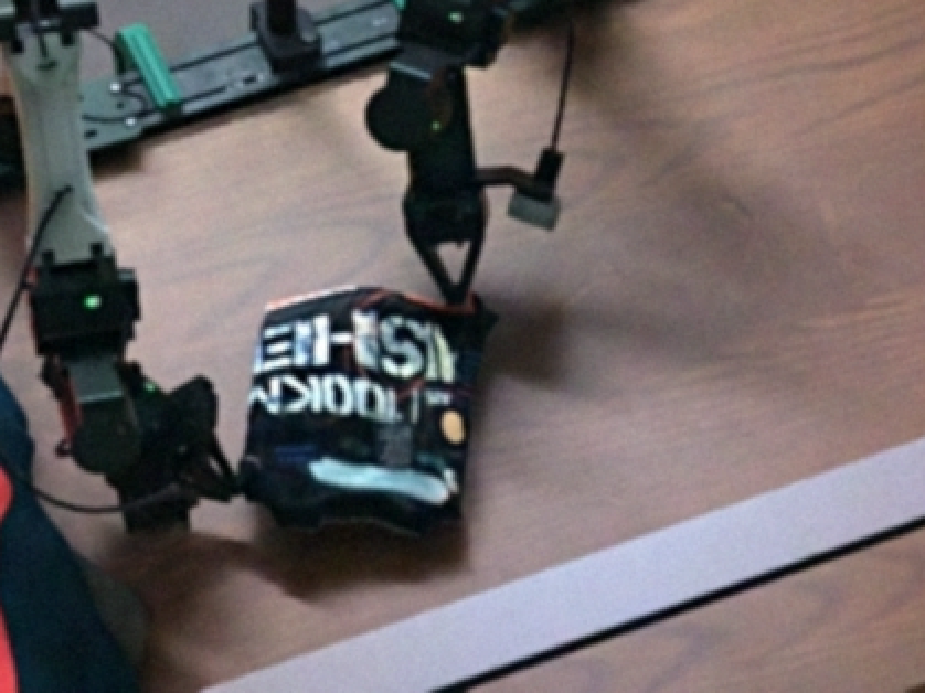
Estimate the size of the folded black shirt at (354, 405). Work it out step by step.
Actual span ≈ 18.1 cm
Opposite edges: (251, 389), (470, 424)
Span in the image = √((470 − 251)² + (424 − 389)²) = 222 px
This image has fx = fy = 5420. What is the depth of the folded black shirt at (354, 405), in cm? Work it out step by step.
Depth = focal length × actual span ÷ span in the image = 5420 × 18.1 ÷ 222 = 441.9 cm
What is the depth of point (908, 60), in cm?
471.6
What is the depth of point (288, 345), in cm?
445.6
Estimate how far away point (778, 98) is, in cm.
469.0
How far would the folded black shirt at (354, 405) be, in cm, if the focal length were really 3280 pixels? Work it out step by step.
Depth = focal length × actual span ÷ span in the image = 3280 × 18.1 ÷ 222 = 267.4 cm
